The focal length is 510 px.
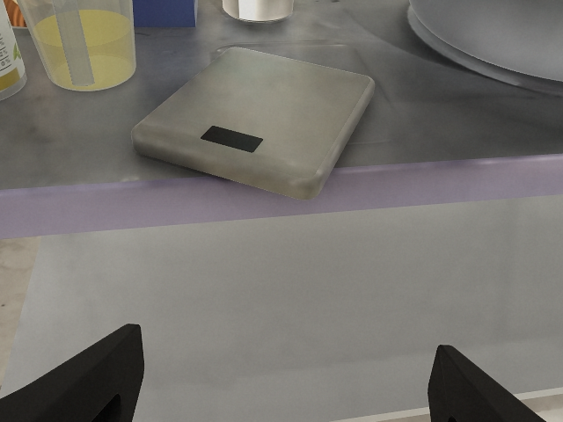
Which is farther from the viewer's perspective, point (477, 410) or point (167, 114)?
point (167, 114)

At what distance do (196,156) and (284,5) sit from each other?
279 millimetres

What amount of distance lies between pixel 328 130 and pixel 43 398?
31.1 cm

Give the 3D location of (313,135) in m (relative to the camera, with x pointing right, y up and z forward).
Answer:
(0.023, 0.053, 0.360)

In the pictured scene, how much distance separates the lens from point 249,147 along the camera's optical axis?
34.6cm

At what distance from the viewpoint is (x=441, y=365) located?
0.106 m

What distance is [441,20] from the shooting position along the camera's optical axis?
0.484 m

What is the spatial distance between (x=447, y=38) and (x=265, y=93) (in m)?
0.211

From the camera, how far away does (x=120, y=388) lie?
101 millimetres

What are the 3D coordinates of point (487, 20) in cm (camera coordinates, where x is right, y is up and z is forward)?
(18.0, 16.6, 44.1)

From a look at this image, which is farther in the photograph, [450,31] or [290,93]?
[450,31]

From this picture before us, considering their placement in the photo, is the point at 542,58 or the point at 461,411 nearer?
the point at 461,411

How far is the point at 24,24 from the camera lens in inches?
19.24

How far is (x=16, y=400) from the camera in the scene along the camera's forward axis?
0.075 metres

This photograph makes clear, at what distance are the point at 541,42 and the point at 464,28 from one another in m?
0.069

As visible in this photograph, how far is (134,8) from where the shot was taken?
511 mm

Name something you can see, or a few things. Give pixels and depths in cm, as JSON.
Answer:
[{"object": "kitchen scale", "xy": [226, 134], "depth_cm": 35.7}]

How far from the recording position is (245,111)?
381mm
